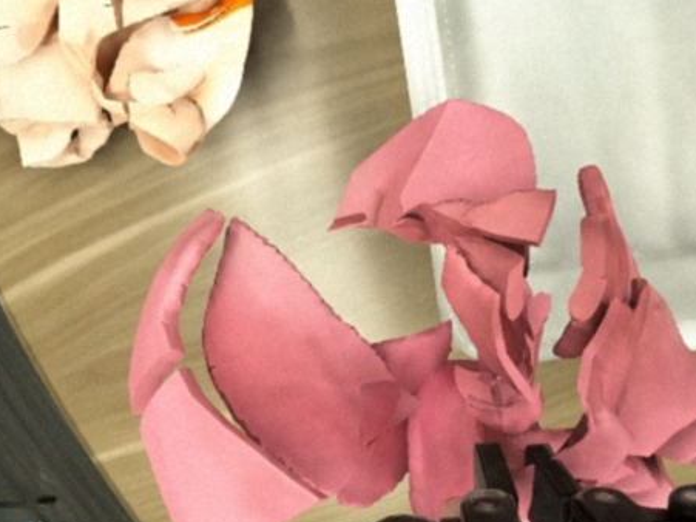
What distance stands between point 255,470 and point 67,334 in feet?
1.148

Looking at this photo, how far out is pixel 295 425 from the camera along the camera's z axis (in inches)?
7.23

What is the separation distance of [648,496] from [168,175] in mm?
344

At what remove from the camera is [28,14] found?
307mm

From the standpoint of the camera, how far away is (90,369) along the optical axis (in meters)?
0.445

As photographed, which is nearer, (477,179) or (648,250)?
(477,179)

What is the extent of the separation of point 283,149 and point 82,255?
0.173 metres

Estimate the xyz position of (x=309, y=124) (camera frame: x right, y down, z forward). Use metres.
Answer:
(-0.025, -0.088, 0.375)

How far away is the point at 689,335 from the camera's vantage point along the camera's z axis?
0.286 metres

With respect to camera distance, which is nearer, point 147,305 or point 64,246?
point 147,305

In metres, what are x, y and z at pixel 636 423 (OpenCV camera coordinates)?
(0.089, 0.049, 0.164)

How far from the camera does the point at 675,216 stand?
1.190 feet

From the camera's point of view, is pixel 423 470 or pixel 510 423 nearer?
pixel 510 423

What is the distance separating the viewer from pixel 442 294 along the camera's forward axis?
0.295 m

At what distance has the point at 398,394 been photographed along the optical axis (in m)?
0.209

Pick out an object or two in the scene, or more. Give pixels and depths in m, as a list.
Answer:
- peach cloth [73,25]: 0.285 m
- pink cloth [344,430]: 0.190 m

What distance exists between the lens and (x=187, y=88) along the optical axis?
0.315m

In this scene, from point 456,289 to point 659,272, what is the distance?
0.877 ft
